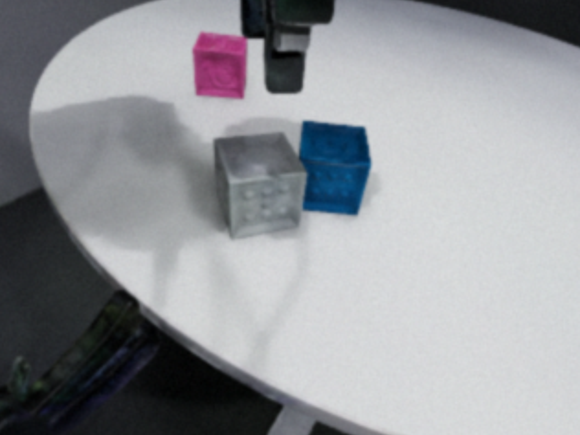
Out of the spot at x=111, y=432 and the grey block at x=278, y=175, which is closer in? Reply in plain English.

Weighing the spot at x=111, y=432 against the grey block at x=278, y=175 for camera distance, the nearer is the grey block at x=278, y=175.

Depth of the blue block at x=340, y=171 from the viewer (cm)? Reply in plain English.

The camera sees the blue block at x=340, y=171 at a depth of 28.4 cm.

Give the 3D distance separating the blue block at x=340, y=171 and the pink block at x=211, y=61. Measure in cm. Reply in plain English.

The 3D distance between the blue block at x=340, y=171 and the pink block at x=211, y=61 comes to 22.4 cm.

